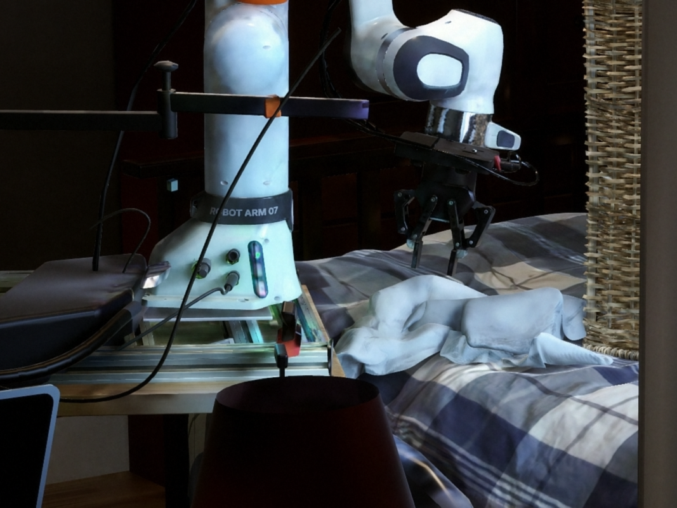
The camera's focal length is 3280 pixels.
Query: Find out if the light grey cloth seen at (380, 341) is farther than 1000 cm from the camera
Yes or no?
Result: no
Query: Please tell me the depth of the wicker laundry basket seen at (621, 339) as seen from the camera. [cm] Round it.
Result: 441
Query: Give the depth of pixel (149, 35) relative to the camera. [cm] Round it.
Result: 629
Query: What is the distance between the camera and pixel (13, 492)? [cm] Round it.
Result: 306
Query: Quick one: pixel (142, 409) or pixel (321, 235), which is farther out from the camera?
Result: pixel (321, 235)
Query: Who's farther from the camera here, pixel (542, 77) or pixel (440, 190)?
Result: pixel (542, 77)
